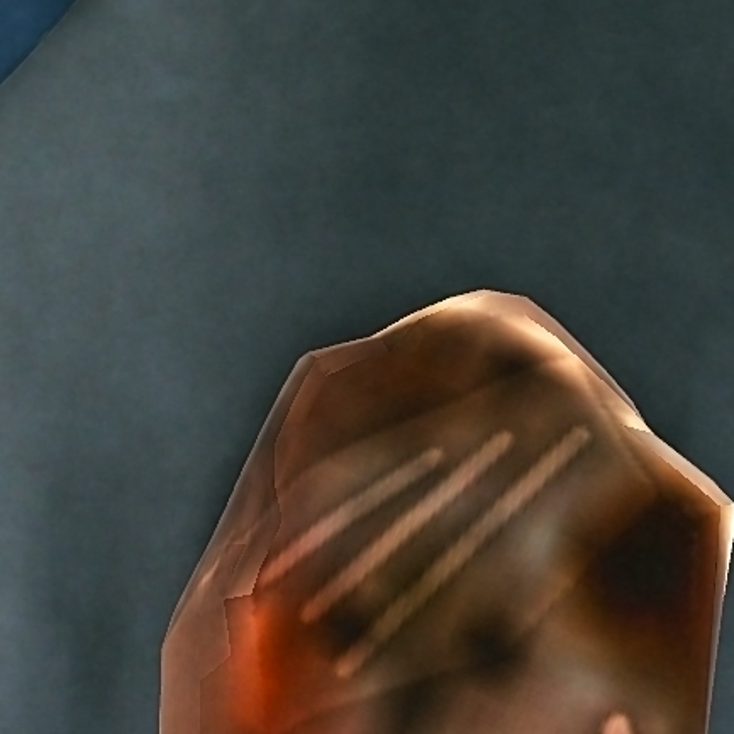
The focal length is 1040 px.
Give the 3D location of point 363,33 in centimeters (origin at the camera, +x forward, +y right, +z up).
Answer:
(14.4, 0.0, 4.5)

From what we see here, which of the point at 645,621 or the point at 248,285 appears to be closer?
the point at 645,621

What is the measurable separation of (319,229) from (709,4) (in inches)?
2.36

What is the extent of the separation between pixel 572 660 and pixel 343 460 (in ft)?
0.10

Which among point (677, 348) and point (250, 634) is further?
point (677, 348)

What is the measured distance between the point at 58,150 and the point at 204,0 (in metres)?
0.03

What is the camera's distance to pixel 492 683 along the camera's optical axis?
10.1 cm

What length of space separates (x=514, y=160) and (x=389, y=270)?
0.02 metres

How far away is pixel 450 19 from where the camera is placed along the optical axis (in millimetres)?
144

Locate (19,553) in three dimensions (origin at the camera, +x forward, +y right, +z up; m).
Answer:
(0.143, -0.048, -0.026)

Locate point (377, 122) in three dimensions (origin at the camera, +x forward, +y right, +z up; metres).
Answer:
(0.143, 0.001, 0.033)

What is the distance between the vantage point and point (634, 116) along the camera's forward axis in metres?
0.14

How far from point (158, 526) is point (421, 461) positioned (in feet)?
0.16

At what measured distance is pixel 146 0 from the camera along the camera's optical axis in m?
0.15

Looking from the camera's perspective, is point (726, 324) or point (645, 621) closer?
point (645, 621)

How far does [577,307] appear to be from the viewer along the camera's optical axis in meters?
0.14

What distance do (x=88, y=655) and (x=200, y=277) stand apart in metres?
0.05

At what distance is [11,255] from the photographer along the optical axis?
14.6 centimetres

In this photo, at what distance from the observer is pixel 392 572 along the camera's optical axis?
0.345ft

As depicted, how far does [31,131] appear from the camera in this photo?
14.7cm

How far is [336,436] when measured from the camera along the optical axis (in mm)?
110
